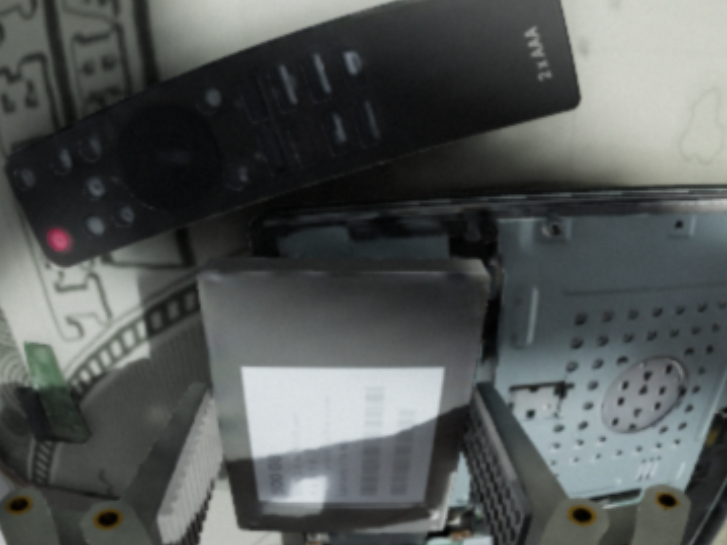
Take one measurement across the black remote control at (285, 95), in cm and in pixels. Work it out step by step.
Actual span ~ 4.2 cm
Edge pixels: (268, 40), (313, 183)
Apparent span = sqrt((313 - 268)**2 + (183 - 40)**2) = 150 px
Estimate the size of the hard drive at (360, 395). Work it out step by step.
Actual span ~ 7.0 cm
Edge pixels: (212, 395), (471, 395)
Apparent span = 471 - 212 = 259 px
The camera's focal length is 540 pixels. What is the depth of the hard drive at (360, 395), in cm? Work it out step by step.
Depth = focal length * actual span / apparent span = 540 * 7.0 / 259 = 14.6 cm
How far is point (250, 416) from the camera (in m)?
0.145
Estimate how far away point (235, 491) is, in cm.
15.9
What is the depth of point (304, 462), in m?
0.153
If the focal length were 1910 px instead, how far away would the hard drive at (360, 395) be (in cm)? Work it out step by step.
Depth = focal length * actual span / apparent span = 1910 * 7.0 / 259 = 51.6 cm
